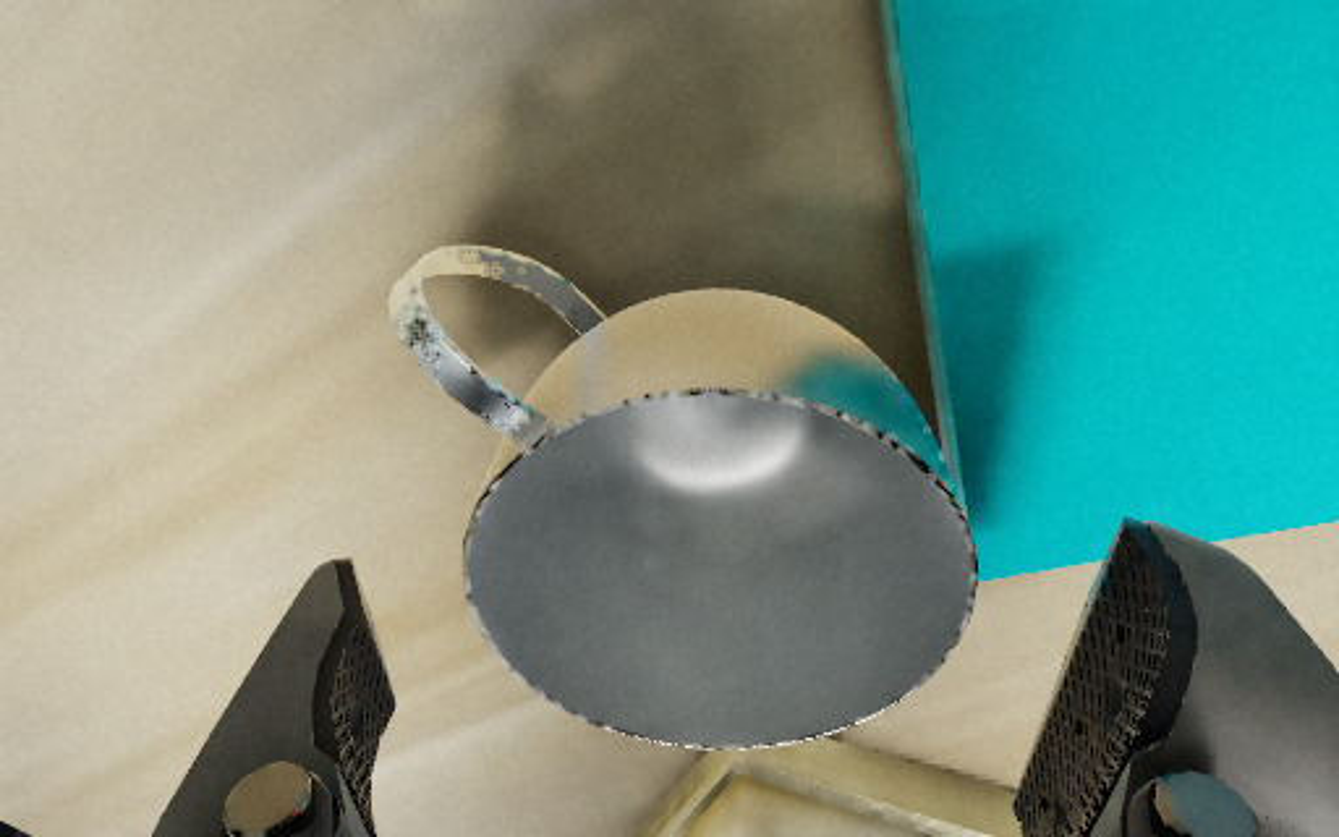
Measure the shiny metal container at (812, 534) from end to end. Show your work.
True size ~ 7.3 cm
Edges: (466, 537), (922, 414)
Apparent size = sqrt((922 - 466)**2 + (537 - 414)**2) = 472 px
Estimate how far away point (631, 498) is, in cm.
17.6
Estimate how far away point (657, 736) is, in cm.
14.6
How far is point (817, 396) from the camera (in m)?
0.103
